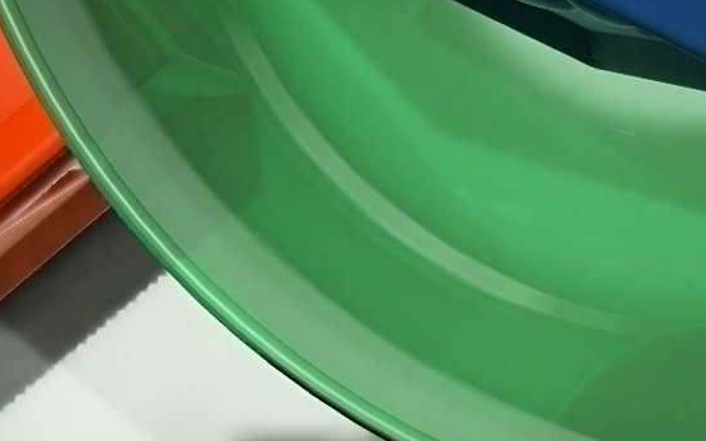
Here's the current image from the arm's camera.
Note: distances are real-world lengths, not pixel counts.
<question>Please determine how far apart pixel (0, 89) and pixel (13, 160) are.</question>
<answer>Approx. 0.4 inches.</answer>
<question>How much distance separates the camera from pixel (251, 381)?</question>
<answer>Approx. 7.7 inches.</answer>
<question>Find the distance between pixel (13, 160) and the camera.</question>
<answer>Approx. 5.6 inches.</answer>
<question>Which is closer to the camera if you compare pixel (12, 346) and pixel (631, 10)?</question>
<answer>Pixel (631, 10).</answer>
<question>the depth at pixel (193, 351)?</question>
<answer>Approx. 7.7 inches.</answer>
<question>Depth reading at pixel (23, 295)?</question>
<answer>Approx. 7.8 inches.</answer>
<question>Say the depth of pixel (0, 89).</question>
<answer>Approx. 5.7 inches.</answer>
